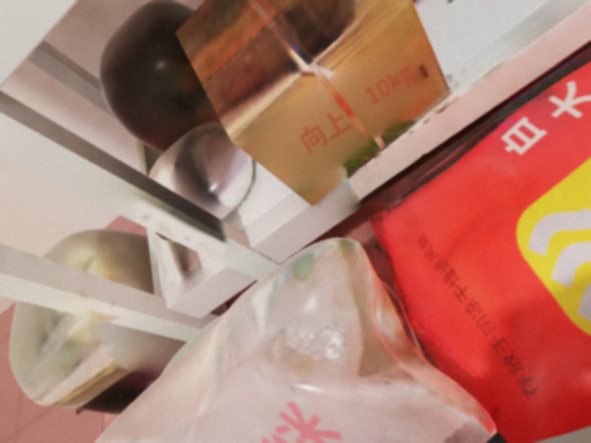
- nearest to cam (the spot at (x=436, y=377)|the spot at (x=89, y=417)): The spot at (x=436, y=377)
- the spot at (x=270, y=187) behind the cardboard box at (x=306, y=77) (depth): 0.216 meters
- the spot at (x=88, y=313) depth value: 0.584 meters
- the spot at (x=562, y=405) z-depth: 0.387 meters
- range to the spot at (x=380, y=320): 0.422 meters
- the spot at (x=545, y=85) depth value: 0.756 meters
